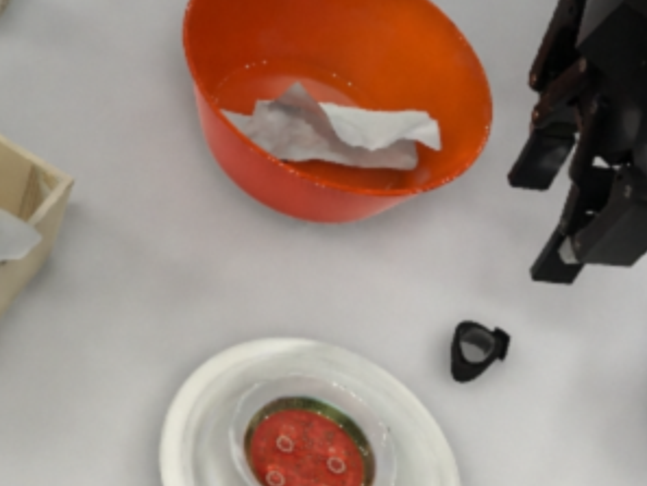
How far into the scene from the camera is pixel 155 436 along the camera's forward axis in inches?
28.00

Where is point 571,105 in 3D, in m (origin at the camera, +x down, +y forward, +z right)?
(-0.064, 0.705, 0.116)

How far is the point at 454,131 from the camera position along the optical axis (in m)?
0.843

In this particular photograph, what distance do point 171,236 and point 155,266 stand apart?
2.3cm

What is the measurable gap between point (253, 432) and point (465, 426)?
123 mm

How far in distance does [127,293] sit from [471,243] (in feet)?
0.694

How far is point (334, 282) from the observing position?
2.644 feet

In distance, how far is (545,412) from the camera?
0.800m

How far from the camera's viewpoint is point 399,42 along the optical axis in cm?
87.7

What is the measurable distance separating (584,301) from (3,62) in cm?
35.3

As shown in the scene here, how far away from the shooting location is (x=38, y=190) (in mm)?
704

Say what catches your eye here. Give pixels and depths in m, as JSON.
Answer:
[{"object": "white crumpled tissue", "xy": [362, 144], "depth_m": 0.811}, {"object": "small container", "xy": [279, 423], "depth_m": 0.725}]

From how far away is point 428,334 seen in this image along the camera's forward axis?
80.6 cm

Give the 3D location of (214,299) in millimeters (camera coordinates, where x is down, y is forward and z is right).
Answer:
(29, 772, -56)

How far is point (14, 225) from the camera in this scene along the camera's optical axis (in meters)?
0.678
